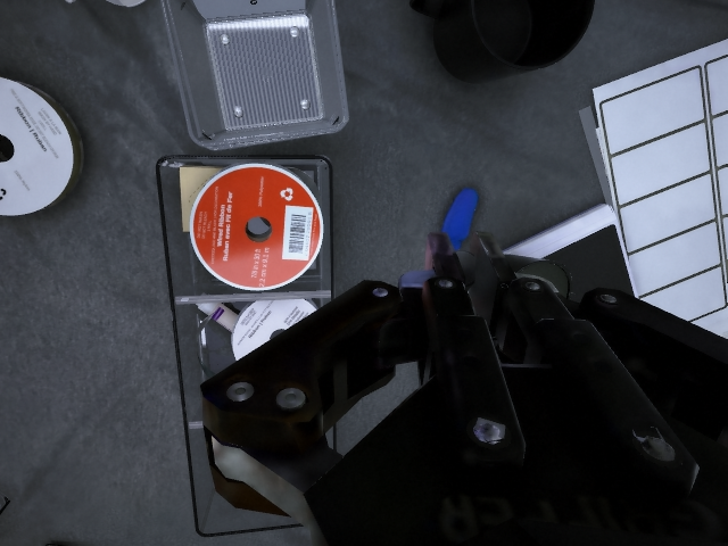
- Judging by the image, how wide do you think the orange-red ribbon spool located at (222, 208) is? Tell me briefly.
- Best guess: 9.8 cm.
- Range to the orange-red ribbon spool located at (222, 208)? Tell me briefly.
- Roughly 34.2 cm.
